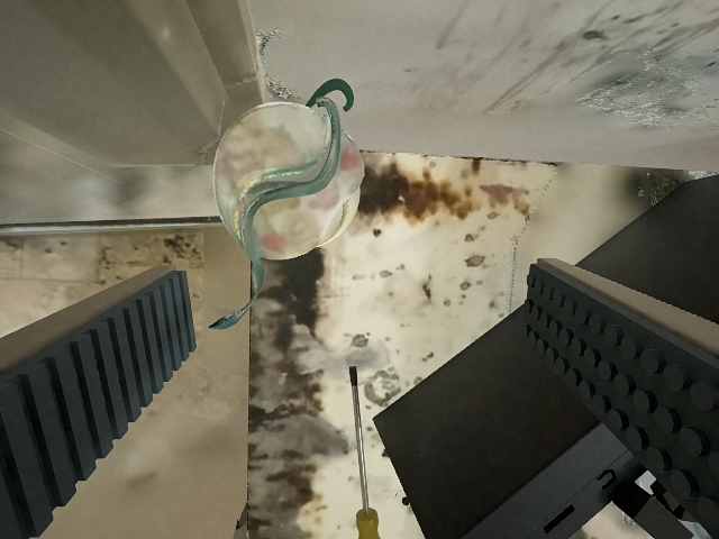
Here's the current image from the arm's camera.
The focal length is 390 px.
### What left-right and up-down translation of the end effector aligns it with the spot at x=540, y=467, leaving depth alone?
9.2 centimetres to the right, 11.5 centimetres down

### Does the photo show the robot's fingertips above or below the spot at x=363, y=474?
above

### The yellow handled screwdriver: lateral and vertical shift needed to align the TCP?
0.9 centimetres to the right, 27.5 centimetres down

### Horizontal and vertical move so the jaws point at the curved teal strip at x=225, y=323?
8.5 centimetres to the left, 7.1 centimetres down

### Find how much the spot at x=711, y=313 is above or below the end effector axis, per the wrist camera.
4.9 centimetres down

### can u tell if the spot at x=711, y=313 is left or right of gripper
right

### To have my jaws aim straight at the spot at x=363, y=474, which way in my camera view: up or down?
down

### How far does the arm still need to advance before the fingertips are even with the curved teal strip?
14.1 centimetres

